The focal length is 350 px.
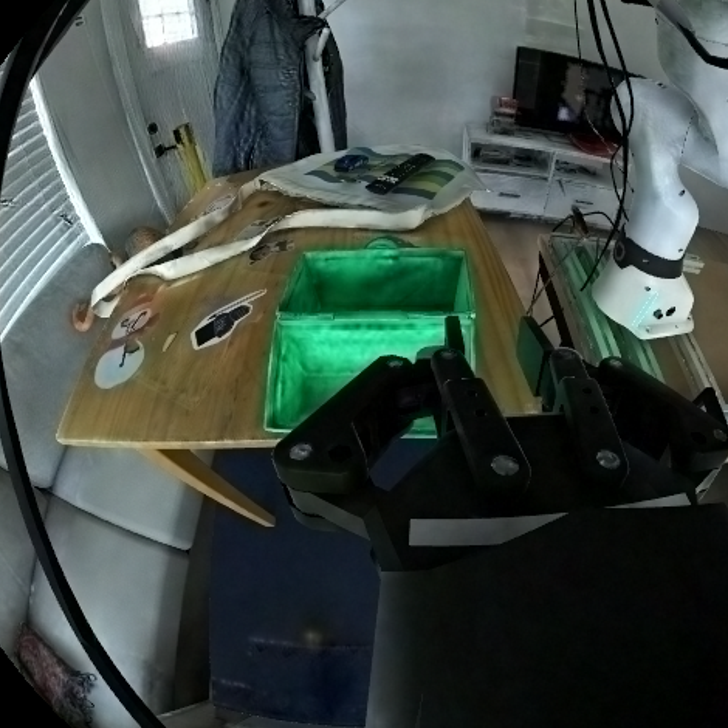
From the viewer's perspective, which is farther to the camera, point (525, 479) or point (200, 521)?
point (200, 521)

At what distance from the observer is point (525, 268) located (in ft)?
5.787

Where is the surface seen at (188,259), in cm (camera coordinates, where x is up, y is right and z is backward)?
(13.0, -23.0, -39.8)

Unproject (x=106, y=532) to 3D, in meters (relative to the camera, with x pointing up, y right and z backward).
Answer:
(-0.459, -0.737, -0.716)

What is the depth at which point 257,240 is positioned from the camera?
41.4 centimetres

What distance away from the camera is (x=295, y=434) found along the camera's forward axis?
0.089 meters

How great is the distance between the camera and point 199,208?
543 mm

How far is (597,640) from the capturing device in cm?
2.1

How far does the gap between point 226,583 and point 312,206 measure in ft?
2.508

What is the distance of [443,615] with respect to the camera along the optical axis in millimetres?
36

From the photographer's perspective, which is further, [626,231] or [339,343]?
[626,231]

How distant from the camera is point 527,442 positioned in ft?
0.261

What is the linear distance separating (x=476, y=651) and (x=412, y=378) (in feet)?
0.304

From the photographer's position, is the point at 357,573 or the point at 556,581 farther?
the point at 357,573

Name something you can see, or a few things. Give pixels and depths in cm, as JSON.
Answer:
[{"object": "black remote control", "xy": [397, 180], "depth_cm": 45.8}]

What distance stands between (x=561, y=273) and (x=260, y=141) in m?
0.768

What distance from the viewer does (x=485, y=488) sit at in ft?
0.213

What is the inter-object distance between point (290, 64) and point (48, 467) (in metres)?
1.326
